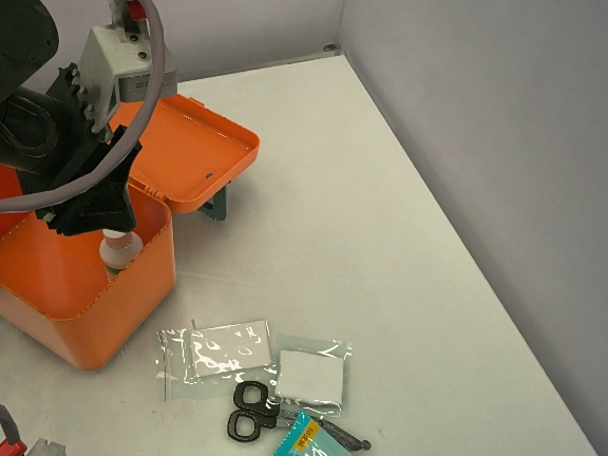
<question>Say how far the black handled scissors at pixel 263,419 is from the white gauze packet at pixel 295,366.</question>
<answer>2.5 inches.</answer>
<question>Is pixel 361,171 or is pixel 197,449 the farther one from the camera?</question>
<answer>Pixel 361,171.</answer>
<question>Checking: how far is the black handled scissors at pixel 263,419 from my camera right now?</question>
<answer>23.1 inches.</answer>
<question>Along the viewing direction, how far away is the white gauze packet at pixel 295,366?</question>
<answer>24.4 inches.</answer>
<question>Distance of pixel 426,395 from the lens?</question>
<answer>24.8 inches.</answer>
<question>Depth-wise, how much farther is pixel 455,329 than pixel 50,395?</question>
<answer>3.7 inches.</answer>
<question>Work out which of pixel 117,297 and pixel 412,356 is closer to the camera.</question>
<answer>Pixel 117,297.</answer>
